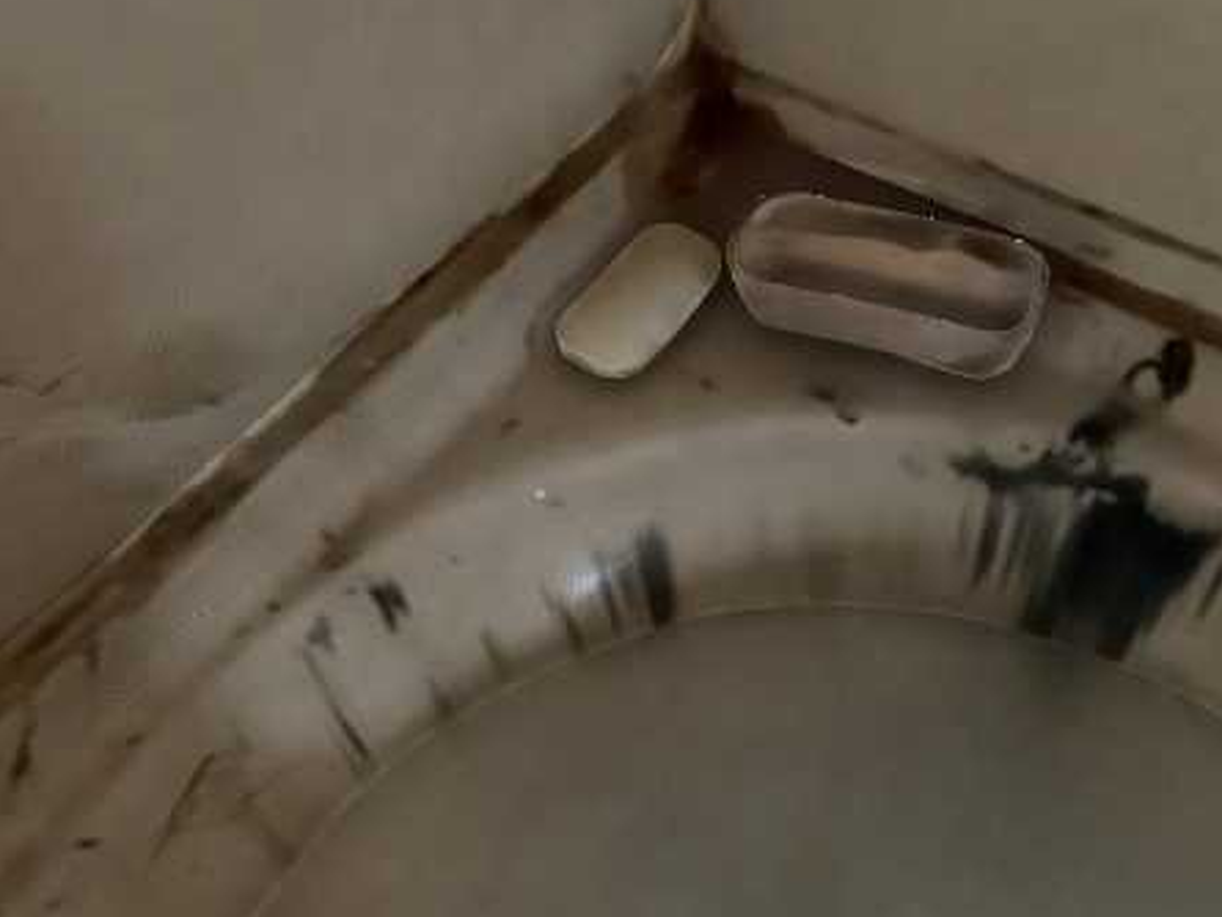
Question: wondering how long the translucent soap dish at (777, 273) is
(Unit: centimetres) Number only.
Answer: 9.9

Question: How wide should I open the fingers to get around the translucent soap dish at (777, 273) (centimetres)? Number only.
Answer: 4.4

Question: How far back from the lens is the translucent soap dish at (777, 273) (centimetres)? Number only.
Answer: 46.5

